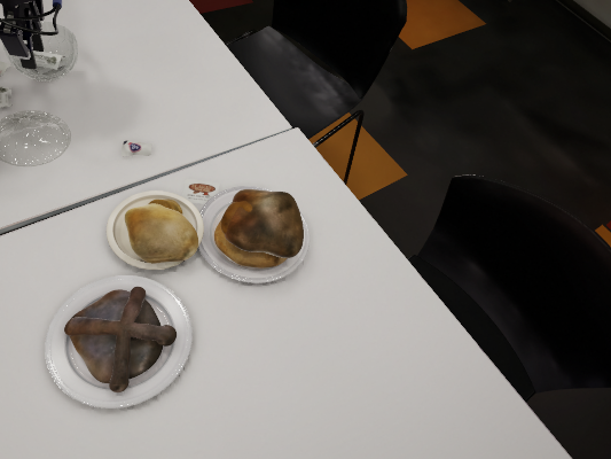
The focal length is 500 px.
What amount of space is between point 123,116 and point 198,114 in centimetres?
13.8

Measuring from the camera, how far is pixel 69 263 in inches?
28.93

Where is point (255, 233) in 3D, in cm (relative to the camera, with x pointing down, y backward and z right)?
(0.6, -72.9, -7.4)

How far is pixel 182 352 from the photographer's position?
27.06 inches

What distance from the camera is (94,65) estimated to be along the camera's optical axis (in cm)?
96.9

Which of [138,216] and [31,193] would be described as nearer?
[138,216]

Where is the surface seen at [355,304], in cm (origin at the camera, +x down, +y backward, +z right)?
(12.0, -80.3, 8.1)

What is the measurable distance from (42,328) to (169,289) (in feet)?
0.568

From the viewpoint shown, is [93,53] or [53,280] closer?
[53,280]

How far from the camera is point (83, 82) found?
0.939 meters

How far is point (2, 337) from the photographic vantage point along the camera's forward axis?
65.7 cm

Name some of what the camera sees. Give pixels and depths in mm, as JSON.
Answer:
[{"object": "bread rolls", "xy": [171, 234], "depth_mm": 717}, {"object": "clear domed lid", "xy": [20, 133], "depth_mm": 804}, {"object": "sachet", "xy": [204, 194], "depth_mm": 854}, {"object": "brown pastries", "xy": [256, 223], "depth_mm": 733}, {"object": "dark brown food", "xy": [130, 344], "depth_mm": 649}]

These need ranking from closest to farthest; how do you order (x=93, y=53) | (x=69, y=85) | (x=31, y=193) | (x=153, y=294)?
(x=153, y=294) < (x=31, y=193) < (x=69, y=85) < (x=93, y=53)

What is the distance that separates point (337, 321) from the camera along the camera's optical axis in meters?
0.778

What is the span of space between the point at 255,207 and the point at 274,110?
0.335 m

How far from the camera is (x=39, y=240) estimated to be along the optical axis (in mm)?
744

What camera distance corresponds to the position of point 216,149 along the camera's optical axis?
918 millimetres

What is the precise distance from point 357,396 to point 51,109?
0.716 metres
